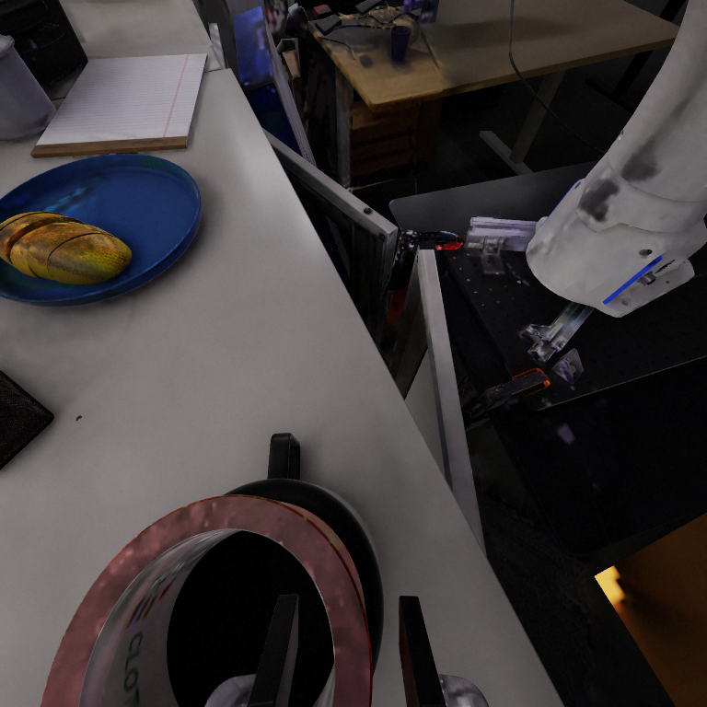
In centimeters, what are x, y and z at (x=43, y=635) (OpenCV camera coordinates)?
(-20.4, 18.6, 20.6)

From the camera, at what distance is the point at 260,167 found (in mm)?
440

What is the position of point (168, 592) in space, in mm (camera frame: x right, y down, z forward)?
(-80, 103, 135)

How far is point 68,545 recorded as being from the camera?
0.752ft

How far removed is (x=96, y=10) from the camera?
0.71 meters

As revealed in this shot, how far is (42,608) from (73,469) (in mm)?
91

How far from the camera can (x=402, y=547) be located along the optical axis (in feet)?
0.75

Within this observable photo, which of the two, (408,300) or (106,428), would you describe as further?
(408,300)

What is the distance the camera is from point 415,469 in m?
0.25

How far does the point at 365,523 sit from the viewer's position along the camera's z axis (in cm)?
23.6

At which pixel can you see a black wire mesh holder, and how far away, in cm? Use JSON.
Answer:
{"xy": [29, 397], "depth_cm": 27.8}

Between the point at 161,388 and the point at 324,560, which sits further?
the point at 161,388

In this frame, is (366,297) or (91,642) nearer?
(91,642)

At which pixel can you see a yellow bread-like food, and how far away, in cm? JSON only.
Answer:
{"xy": [43, 250], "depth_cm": 31.6}

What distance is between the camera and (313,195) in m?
0.61

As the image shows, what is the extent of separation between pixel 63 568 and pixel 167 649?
15.4 cm

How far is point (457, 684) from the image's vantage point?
87 millimetres

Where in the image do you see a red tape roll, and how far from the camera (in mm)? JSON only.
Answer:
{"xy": [126, 666], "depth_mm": 112}

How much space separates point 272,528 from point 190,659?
8.3 centimetres

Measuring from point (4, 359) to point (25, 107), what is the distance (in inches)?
16.34

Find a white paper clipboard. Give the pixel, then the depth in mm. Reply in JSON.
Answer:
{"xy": [166, 98], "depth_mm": 515}
